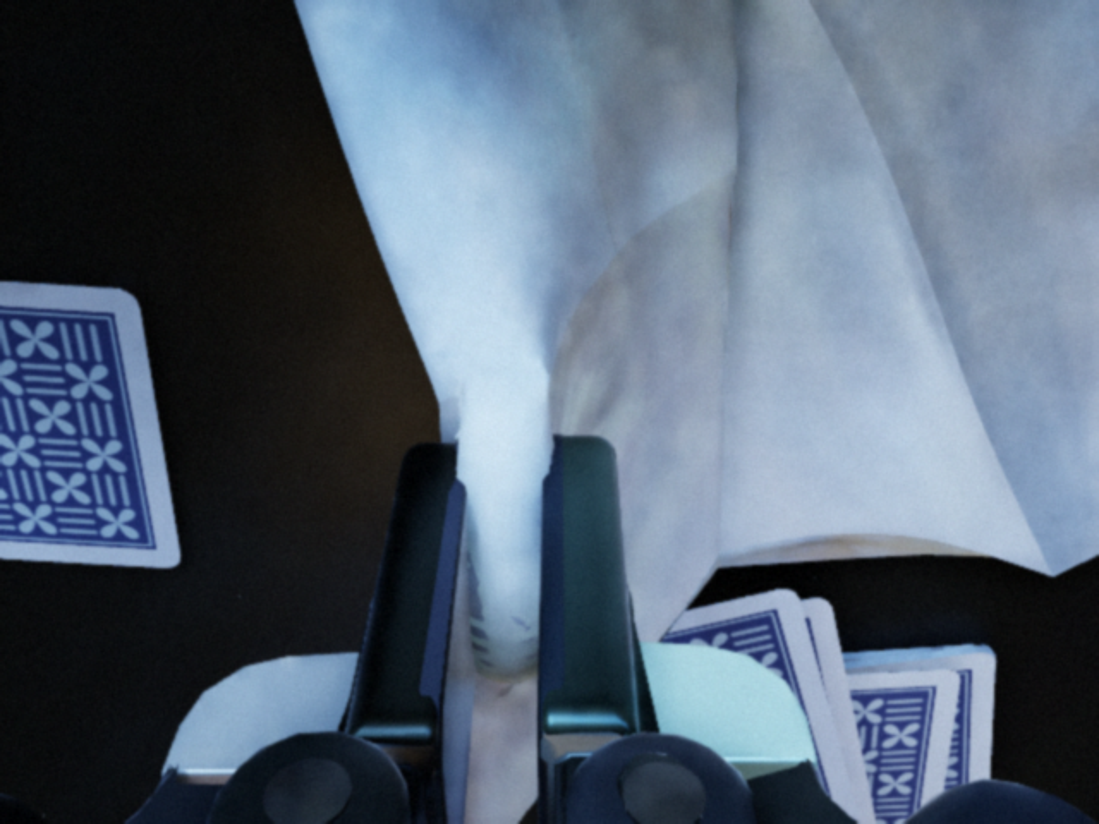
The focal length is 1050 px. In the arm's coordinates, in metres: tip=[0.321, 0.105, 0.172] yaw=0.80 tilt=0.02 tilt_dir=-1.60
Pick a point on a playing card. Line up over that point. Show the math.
Playing card: pixel (826, 642)
Going straight down, the gripper lands at: (532, 217)
Gap right in the image: about 0.060 m
Gap up in the image: about -0.087 m
Image right, in the arm's axes = (cos(yaw), sin(yaw)) = (cos(0.80), sin(0.80)) = (0.697, 0.717)
Image up, in the arm's axes = (-sin(yaw), cos(yaw)) = (-0.717, 0.697)
Move = gap right * image right + gap up * image up = 0.060 * (0.697, 0.717) + (-0.087) * (-0.717, 0.697) = (0.104, -0.018) m
Goal = tip + move = (0.321, 0.105) + (0.104, -0.018) = (0.425, 0.087) m
Length of the move = sqrt(0.104^2 + (-0.018)^2) = 0.106 m
Lined up before moving (within 0.02 m)? 0.106 >= 0.02, so no
